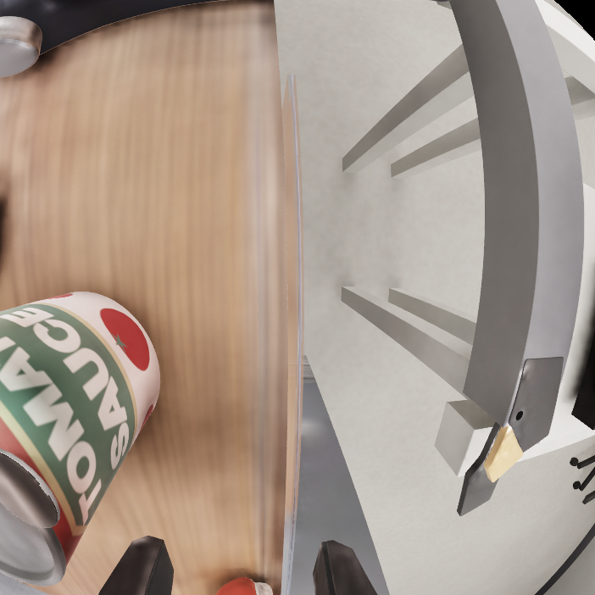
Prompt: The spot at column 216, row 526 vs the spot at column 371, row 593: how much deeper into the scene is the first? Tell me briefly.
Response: Close to 5.6 cm.

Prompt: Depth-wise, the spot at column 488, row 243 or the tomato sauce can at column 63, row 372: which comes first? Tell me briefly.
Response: The tomato sauce can at column 63, row 372, I think.

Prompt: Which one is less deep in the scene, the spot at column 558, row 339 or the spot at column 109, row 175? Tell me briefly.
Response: It looks like the spot at column 109, row 175 is nearer.

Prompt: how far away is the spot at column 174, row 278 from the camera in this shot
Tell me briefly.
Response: Somewhere near 9.5 cm.

